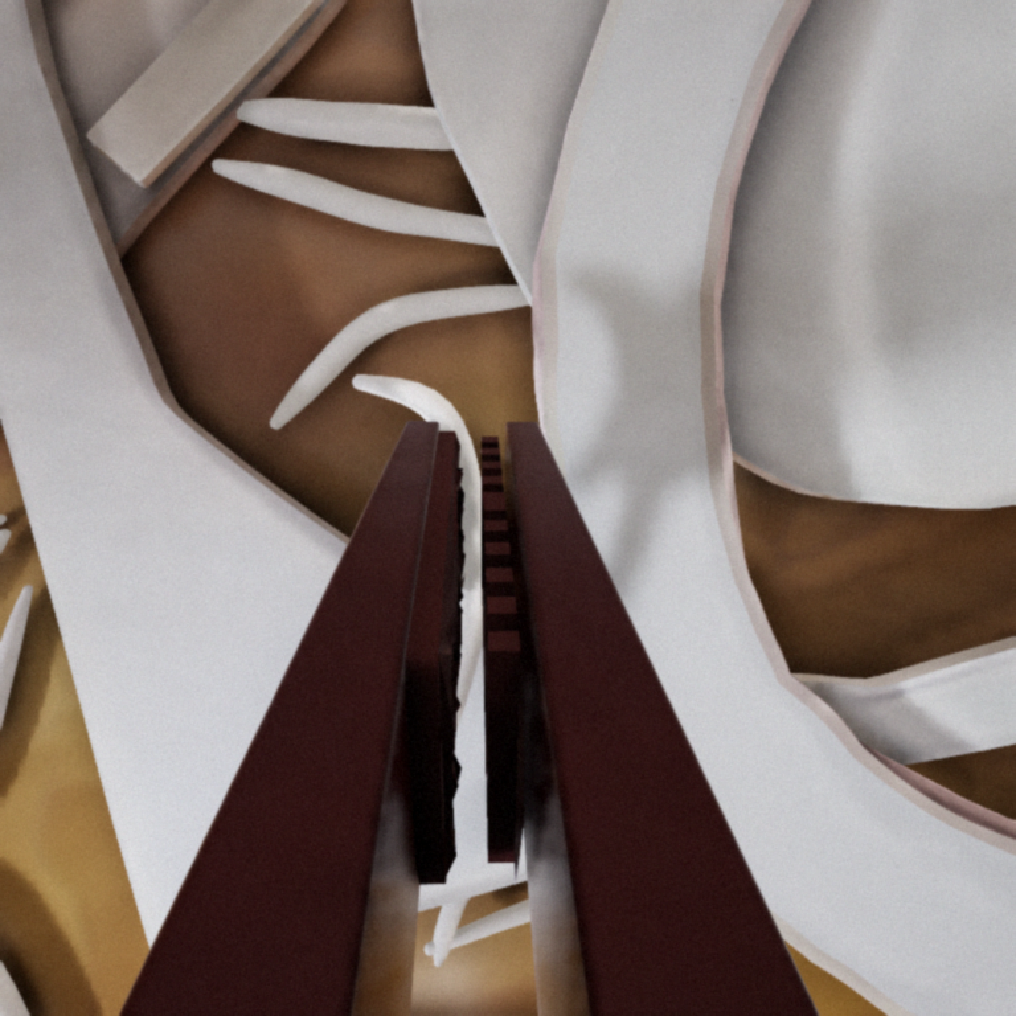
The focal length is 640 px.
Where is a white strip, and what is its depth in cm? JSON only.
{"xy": [345, 122], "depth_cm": 11.2}
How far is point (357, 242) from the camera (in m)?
0.117
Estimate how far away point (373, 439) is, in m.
0.116
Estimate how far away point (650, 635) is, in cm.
9.9
